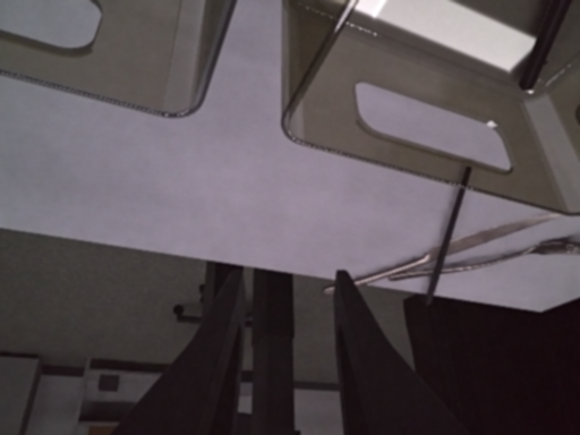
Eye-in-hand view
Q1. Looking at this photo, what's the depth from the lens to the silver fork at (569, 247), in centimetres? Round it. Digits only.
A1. 38

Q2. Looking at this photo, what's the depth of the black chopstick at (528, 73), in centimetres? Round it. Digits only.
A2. 21

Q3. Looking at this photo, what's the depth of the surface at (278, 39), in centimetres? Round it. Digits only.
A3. 20

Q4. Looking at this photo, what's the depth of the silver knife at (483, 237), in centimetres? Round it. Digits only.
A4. 37

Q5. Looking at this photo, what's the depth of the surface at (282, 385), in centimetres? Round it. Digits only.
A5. 68

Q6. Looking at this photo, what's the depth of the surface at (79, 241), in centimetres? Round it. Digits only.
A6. 169

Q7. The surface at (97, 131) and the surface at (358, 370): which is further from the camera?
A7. surface at (97, 131)

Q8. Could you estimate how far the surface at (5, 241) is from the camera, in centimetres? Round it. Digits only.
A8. 168

